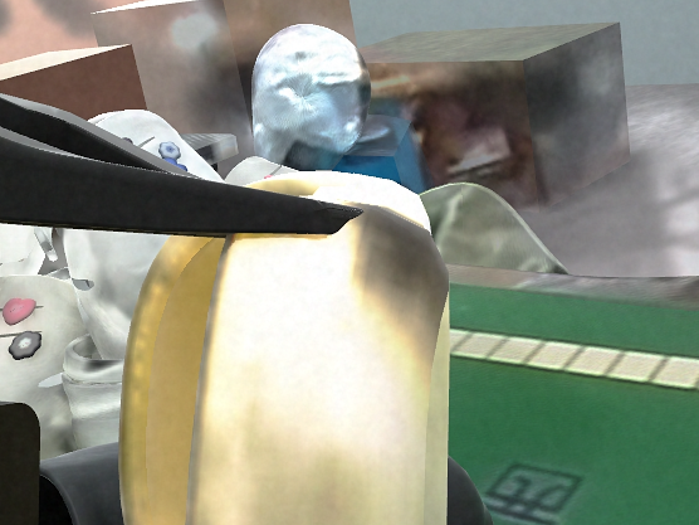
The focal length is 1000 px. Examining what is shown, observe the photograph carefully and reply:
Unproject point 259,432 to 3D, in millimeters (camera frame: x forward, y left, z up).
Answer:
(93, 8, -16)

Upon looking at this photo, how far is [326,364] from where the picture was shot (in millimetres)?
96

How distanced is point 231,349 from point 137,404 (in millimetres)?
144

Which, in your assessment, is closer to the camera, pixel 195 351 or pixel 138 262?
pixel 195 351

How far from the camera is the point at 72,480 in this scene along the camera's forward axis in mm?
493

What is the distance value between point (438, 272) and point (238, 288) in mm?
25

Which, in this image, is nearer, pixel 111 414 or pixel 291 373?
pixel 291 373

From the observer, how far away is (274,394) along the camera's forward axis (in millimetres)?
94

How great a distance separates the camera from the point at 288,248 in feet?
0.349

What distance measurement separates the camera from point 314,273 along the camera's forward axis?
104mm

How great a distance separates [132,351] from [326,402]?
14.9 centimetres

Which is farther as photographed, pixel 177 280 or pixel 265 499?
pixel 177 280

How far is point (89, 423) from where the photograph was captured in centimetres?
68.1

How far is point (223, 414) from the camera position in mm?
94

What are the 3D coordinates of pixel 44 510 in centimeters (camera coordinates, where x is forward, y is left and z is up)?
(55.6, 16.9, -13.8)

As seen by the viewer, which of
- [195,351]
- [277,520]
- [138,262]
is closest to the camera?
[277,520]

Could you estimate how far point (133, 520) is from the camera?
229 mm

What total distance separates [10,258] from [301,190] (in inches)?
24.63

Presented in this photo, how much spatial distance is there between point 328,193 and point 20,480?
80 millimetres

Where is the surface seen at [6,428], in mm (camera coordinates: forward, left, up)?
(168, 57, -28)

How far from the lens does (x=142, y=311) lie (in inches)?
9.22

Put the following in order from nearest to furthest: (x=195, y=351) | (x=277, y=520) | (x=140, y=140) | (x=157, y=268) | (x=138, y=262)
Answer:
(x=277, y=520)
(x=157, y=268)
(x=195, y=351)
(x=138, y=262)
(x=140, y=140)

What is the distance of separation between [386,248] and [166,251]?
131mm
